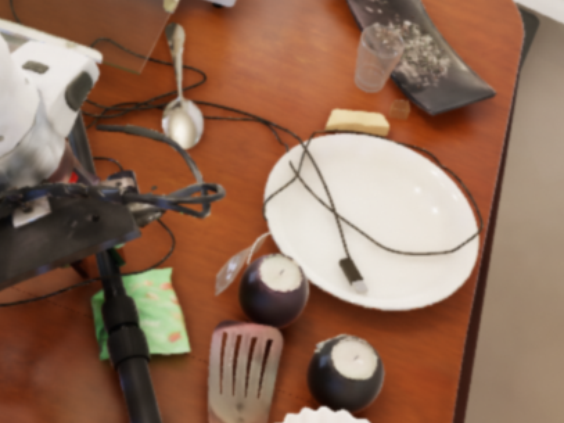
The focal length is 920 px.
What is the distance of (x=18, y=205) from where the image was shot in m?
0.632

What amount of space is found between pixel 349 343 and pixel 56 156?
29.8 cm

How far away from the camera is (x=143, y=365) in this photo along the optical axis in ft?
2.487

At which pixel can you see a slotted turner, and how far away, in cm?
(250, 416), 77.8 cm

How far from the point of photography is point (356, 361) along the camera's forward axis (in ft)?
2.547

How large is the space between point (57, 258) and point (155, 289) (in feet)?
0.701

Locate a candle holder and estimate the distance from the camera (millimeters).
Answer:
(348, 370), 768 millimeters

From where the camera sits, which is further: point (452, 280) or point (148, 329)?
point (452, 280)

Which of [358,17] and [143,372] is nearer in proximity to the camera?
[143,372]

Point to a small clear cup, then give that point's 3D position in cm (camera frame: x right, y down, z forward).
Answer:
(369, 78), at (10.0, -15.2, 105.7)

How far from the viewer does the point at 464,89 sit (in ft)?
3.543

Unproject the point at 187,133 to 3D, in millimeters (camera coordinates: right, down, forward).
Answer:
(-99, -81, 961)

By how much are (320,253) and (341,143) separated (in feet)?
0.446

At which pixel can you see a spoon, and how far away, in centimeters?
(187,114), 97.2 centimeters

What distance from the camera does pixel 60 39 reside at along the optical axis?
0.967 m

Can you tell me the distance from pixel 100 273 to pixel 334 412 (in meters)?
0.238

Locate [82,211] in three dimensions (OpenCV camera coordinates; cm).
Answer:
(-13.7, 0.0, 62.9)

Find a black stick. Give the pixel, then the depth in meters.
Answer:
(130, 366), 0.753 meters

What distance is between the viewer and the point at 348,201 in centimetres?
95.8

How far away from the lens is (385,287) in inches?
35.31

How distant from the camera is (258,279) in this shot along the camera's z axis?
0.806m

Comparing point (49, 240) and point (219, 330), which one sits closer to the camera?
point (49, 240)
